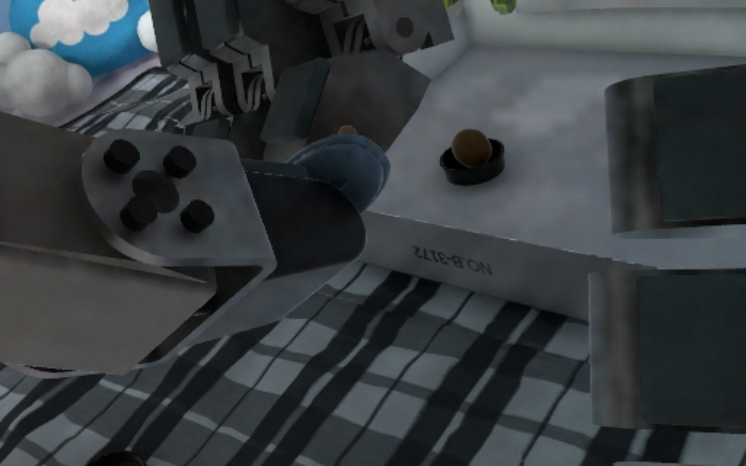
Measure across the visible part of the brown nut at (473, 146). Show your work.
Real size ≈ 1.8 cm
Opposite edges: (459, 161), (484, 135)
Size in pixels = sqrt((484 - 459)^2 + (161 - 135)^2) = 36 px
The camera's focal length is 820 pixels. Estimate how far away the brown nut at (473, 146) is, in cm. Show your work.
Distance from the camera = focal length * real size / size in pixels = 820 * 1.8 / 36 = 41.0 cm
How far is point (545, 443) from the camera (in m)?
0.263
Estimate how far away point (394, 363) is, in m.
0.317
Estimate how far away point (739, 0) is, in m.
0.420
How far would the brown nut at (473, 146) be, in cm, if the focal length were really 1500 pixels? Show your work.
Distance from the camera = focal length * real size / size in pixels = 1500 * 1.8 / 36 = 75.0 cm
